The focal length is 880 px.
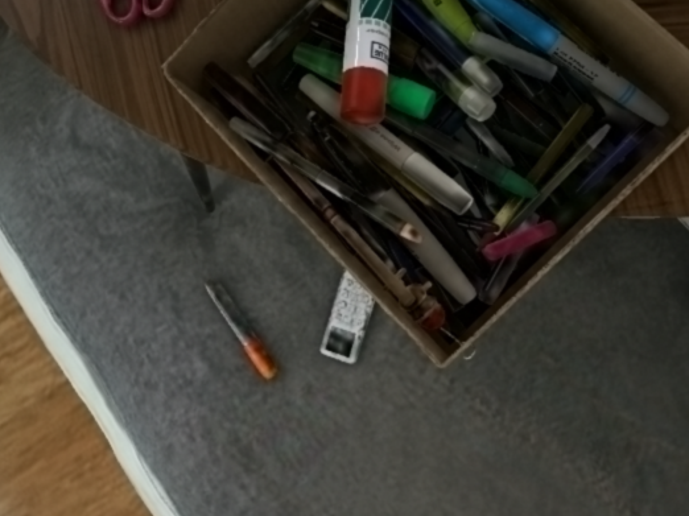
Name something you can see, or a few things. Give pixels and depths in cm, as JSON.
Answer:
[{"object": "highlighter", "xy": [445, 81], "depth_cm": 52.5}, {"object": "white remote", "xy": [343, 312], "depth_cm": 105.1}, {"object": "white marker", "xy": [399, 151], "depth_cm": 51.8}, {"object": "orange tipped rod", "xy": [246, 338], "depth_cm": 106.5}]

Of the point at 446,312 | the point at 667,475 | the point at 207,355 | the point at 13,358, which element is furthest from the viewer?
the point at 13,358

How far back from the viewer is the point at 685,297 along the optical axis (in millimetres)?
1011

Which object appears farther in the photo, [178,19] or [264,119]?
[178,19]

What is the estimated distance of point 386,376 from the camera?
1.037 meters

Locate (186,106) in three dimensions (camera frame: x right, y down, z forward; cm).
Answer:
(-10.9, -10.5, 60.3)

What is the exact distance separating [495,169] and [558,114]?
0.180ft

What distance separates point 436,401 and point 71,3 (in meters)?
0.612

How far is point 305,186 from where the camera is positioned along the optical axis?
518 millimetres

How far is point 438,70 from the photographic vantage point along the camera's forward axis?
1.732 ft

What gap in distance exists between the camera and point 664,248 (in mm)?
1013

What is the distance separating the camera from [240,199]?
43.28 inches

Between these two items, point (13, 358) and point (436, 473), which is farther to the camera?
point (13, 358)

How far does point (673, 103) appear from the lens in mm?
520

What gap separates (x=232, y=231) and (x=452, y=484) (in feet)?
1.311

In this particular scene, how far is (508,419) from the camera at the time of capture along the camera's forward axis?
1.014 metres

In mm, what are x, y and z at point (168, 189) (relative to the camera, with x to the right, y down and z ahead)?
(-226, -88, 1122)

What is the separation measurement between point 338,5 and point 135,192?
2.110 ft
